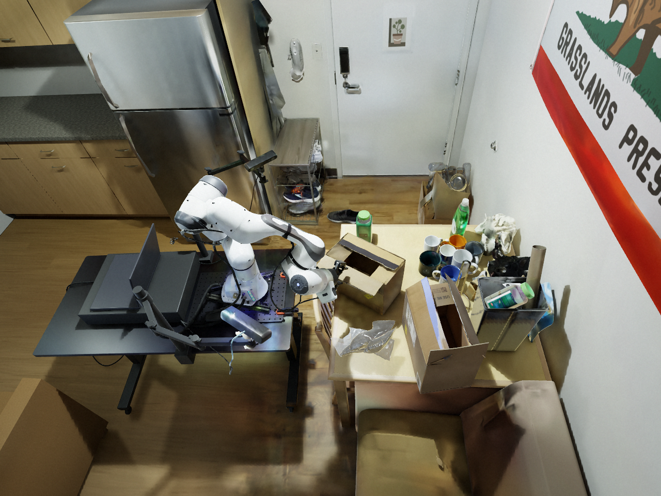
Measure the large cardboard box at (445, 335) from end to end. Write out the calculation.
True size ≈ 41.7 cm
Opposite edges: (433, 284), (459, 388)
Size in pixels = √((459 - 433)² + (388 - 284)²) = 107 px
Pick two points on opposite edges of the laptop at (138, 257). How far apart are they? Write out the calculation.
True size ≈ 42.7 cm
Opposite edges: (114, 309), (154, 226)
Size in pixels = √((154 - 114)² + (309 - 226)²) = 92 px
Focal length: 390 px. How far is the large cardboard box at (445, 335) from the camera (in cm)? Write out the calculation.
Distance from the camera = focal length · true size / size in pixels = 390 · 41.7 / 107 = 152.0 cm
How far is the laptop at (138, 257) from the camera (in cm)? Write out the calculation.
Distance from the camera = focal length · true size / size in pixels = 390 · 42.7 / 92 = 181.0 cm
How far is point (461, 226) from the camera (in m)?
1.95
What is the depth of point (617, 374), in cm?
117.7
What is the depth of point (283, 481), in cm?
210.5
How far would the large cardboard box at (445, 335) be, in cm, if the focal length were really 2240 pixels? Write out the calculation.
Distance from the camera = focal length · true size / size in pixels = 2240 · 41.7 / 107 = 873.0 cm
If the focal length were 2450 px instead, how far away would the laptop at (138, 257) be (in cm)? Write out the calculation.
Distance from the camera = focal length · true size / size in pixels = 2450 · 42.7 / 92 = 1137.1 cm
